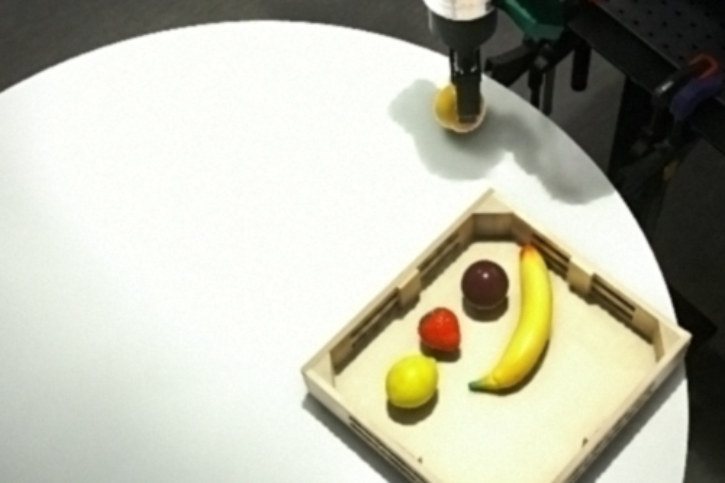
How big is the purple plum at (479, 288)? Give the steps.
Physical span: about 5.2 cm
Opposite edges: (467, 301), (501, 267)
Apparent span = sqrt((501 - 467)^2 + (301 - 267)^2) = 48 px
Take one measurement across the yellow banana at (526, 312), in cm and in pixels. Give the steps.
Physical span: about 15.1 cm
Opposite edges: (497, 388), (545, 265)
Apparent span = sqrt((545 - 497)^2 + (388 - 265)^2) = 132 px
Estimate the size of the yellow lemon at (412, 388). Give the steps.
Physical span: about 5.4 cm
Opposite edges: (412, 355), (412, 407)
Apparent span = 407 - 355 = 52 px
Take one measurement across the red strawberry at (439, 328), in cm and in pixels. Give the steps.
Physical span: about 4.5 cm
Opposite edges: (439, 307), (439, 349)
Apparent span = 349 - 307 = 42 px
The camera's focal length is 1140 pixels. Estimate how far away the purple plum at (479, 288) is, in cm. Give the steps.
Distance from the camera = focal length * physical span / apparent span = 1140 * 5.2 / 48 = 123.5 cm
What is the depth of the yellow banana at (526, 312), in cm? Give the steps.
Distance from the camera = focal length * physical span / apparent span = 1140 * 15.1 / 132 = 130.4 cm
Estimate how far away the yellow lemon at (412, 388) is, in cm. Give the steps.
Distance from the camera = focal length * physical span / apparent span = 1140 * 5.4 / 52 = 118.4 cm
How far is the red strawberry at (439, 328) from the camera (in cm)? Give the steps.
Distance from the camera = focal length * physical span / apparent span = 1140 * 4.5 / 42 = 122.1 cm
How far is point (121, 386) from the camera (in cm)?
123.1
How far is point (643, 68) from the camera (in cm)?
141.1
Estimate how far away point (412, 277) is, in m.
1.231
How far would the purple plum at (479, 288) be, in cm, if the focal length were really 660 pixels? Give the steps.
Distance from the camera = focal length * physical span / apparent span = 660 * 5.2 / 48 = 71.5 cm
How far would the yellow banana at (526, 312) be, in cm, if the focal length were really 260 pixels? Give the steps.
Distance from the camera = focal length * physical span / apparent span = 260 * 15.1 / 132 = 29.7 cm
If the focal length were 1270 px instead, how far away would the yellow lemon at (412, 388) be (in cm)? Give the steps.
Distance from the camera = focal length * physical span / apparent span = 1270 * 5.4 / 52 = 131.9 cm
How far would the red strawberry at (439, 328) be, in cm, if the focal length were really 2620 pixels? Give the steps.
Distance from the camera = focal length * physical span / apparent span = 2620 * 4.5 / 42 = 280.7 cm
